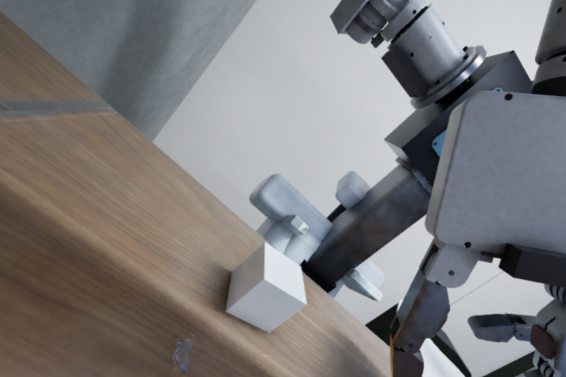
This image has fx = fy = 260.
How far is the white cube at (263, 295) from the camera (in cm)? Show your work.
Actual size ≈ 9.1 cm
Opposite edges: (246, 321), (289, 258)
Apparent size = sqrt((289 - 246)^2 + (321 - 258)^2) = 76 px
Distance from the camera = focal length * actual size / apparent size = 260 * 9.1 / 76 = 31.1 cm
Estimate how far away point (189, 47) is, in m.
0.916
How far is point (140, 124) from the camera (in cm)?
105.0
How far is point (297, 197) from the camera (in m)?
0.768
